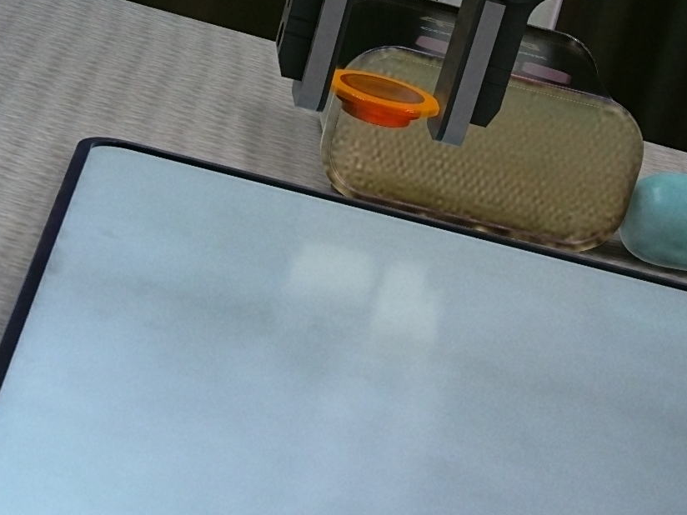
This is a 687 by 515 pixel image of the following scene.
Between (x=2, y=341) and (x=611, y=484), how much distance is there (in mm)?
142

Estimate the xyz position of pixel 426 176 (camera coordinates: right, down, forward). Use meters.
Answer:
(0.025, -0.024, 0.798)

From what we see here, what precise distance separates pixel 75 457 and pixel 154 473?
0.65 inches

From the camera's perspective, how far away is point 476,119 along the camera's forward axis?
2.111ft

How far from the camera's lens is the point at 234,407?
1.933 feet

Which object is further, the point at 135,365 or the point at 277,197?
the point at 277,197

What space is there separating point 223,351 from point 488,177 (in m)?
0.196

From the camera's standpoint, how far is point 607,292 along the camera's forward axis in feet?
2.498

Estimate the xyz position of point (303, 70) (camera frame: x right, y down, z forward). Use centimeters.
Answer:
(-0.9, -4.5, 63.7)

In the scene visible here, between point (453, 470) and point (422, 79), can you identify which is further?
point (422, 79)

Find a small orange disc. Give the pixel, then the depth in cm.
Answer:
[394,101], 63.9 cm

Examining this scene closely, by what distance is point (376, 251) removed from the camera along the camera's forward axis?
0.738 metres

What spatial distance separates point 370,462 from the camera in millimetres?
578

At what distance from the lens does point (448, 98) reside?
638 millimetres

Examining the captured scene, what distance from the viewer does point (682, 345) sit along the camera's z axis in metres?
0.730

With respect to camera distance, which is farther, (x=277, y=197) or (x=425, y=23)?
(x=425, y=23)

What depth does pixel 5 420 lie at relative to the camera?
1.791ft

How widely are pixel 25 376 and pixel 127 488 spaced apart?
0.182ft
